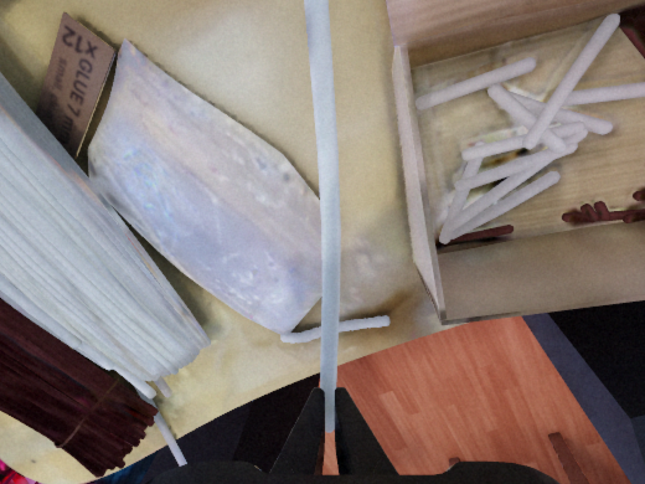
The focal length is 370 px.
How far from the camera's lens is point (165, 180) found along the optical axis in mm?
211

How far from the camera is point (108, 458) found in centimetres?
25.4

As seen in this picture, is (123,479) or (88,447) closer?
(88,447)

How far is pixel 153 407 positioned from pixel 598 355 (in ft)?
1.18

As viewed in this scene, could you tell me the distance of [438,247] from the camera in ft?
0.72

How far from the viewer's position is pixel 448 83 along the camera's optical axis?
0.610ft

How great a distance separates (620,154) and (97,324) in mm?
295

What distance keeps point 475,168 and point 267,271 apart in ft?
0.42

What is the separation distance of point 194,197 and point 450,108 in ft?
0.48

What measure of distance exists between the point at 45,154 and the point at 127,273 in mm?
72

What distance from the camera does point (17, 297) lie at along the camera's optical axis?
23.0 cm

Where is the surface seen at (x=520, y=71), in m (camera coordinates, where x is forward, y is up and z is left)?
(0.176, 0.079, -0.092)

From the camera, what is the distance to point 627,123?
18.4cm

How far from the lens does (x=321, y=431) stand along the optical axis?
11.7 centimetres

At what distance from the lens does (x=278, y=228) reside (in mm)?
214

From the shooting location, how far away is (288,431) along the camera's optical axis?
0.53 meters

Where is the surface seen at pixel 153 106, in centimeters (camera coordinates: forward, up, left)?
(19.9, 7.2, 9.0)

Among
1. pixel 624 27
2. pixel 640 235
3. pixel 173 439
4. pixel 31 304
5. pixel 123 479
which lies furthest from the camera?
pixel 123 479

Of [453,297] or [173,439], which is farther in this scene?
[173,439]

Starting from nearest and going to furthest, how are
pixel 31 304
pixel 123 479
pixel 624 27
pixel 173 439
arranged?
pixel 624 27 → pixel 31 304 → pixel 173 439 → pixel 123 479

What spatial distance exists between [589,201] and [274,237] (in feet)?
0.56

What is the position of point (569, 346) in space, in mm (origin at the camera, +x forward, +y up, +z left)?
(343, -95, -225)

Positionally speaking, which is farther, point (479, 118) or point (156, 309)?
point (156, 309)
